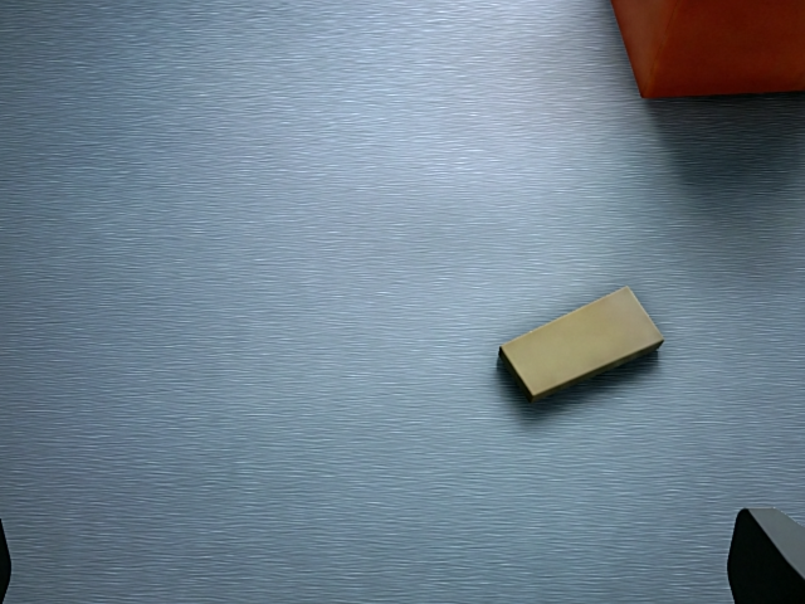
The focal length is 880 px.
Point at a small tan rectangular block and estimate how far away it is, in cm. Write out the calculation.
Pixel: (551, 366)
Endpoints: (513, 378), (647, 315)
Apparent size = √((647 - 513)² + (378 - 315)²) = 148 px
Physical size ≈ 6.9 cm
Distance from the camera = focal length × physical size / apparent size = 880 × 6.9 / 148 = 41.0 cm
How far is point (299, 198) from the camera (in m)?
0.443
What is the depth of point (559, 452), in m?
0.388
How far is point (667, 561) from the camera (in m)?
0.369
